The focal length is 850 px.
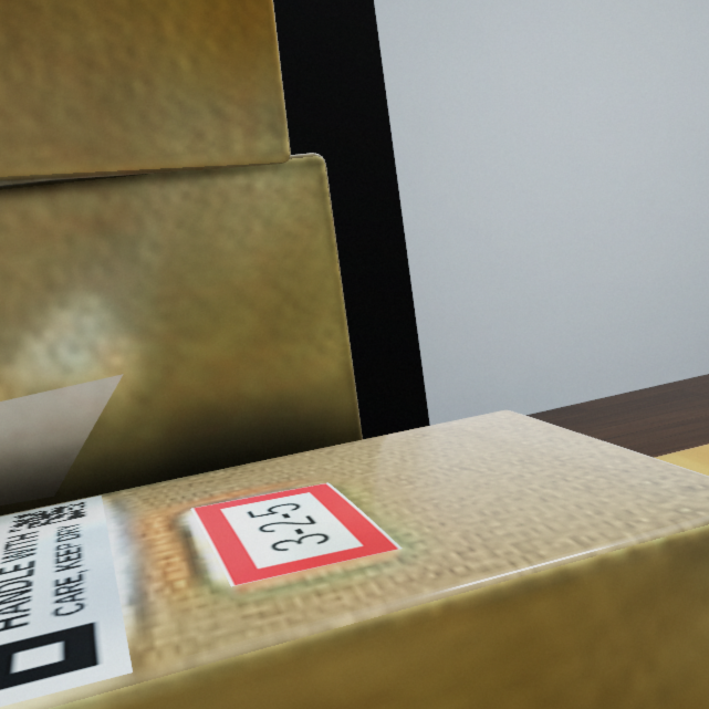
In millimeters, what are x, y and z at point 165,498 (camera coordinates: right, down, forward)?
(-33, 25, 148)

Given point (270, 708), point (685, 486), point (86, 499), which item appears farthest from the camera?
point (86, 499)

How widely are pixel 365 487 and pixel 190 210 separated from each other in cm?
6.6

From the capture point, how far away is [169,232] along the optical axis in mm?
165

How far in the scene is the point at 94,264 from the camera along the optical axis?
0.534 feet

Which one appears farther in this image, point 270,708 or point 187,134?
point 187,134

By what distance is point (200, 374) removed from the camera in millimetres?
173

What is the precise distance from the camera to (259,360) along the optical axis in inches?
6.91

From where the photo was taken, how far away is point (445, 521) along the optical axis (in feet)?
0.393

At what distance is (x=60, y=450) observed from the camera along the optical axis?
167mm

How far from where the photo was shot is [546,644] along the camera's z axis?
0.104 metres

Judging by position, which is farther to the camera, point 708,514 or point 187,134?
point 187,134

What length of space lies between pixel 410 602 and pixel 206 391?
87mm

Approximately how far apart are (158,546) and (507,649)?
5.1 cm

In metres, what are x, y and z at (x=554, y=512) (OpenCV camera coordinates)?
(0.028, 0.022, 0.119)

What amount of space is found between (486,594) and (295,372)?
8.6 cm

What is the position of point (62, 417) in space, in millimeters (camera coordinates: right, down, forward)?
(-57, 12, 167)

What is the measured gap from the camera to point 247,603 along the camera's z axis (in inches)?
3.99

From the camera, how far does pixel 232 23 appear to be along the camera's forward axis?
6.36 inches

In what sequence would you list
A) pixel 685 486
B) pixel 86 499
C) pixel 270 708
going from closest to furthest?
pixel 270 708
pixel 685 486
pixel 86 499

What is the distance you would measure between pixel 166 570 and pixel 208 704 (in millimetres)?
26

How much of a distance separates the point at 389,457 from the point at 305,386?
30mm
